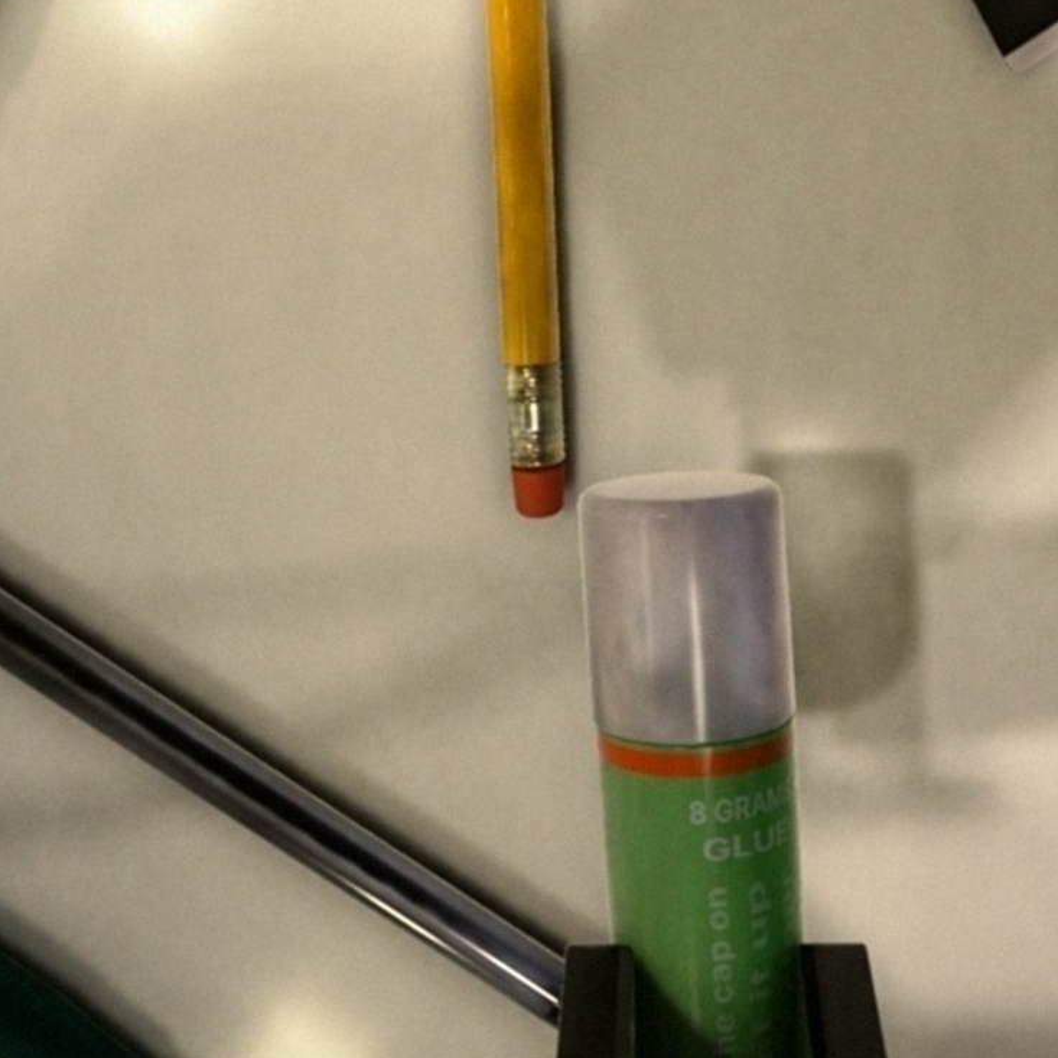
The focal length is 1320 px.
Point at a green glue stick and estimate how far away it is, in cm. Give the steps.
Pixel: (736, 940)
Edge pixels: (599, 778), (796, 765)
Apparent size = sqrt((796 - 599)**2 + (778 - 765)**2) = 197 px
Real size ~ 2.0 cm
Depth = focal length * real size / apparent size = 1320 * 2.0 / 197 = 13.4 cm
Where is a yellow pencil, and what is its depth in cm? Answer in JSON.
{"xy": [537, 383], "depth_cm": 17.2}
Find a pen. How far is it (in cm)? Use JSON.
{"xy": [338, 858], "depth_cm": 18.1}
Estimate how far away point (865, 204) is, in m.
0.175
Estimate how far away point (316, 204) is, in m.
0.175
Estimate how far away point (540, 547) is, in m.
0.183
